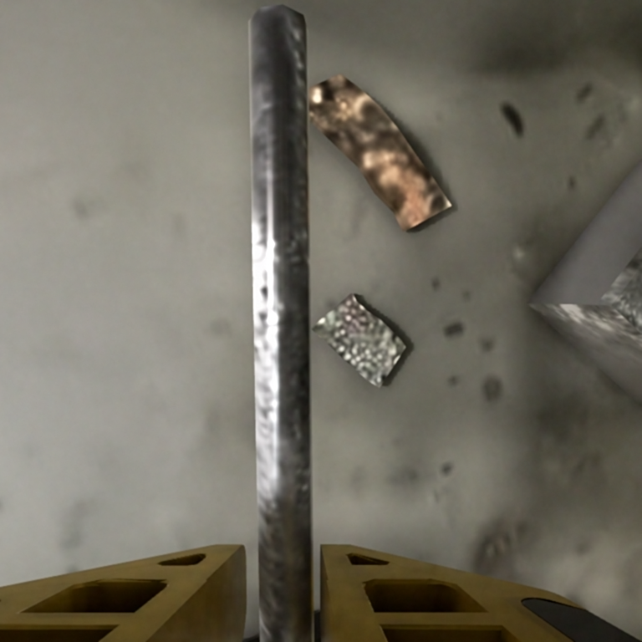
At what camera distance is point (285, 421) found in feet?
0.20

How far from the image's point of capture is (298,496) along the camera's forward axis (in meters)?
0.06

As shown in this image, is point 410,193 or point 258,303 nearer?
point 258,303

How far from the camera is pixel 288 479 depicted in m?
0.06

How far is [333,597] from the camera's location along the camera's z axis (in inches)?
1.68

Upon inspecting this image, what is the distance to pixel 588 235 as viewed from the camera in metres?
0.15

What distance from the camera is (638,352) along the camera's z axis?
5.17 inches

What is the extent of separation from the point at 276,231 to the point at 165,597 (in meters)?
0.05

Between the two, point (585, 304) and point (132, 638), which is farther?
point (585, 304)

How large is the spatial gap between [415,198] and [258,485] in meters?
0.11

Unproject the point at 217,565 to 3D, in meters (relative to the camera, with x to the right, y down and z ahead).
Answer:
(-0.014, 0.033, 0.054)

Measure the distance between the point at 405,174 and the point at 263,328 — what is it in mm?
97

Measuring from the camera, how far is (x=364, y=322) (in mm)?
139

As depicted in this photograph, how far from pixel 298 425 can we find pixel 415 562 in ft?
0.08

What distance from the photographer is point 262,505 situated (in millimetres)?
63

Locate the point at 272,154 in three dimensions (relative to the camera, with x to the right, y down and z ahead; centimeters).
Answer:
(-0.7, -2.4, 5.8)

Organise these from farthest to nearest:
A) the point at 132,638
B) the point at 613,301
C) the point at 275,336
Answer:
the point at 613,301 → the point at 275,336 → the point at 132,638
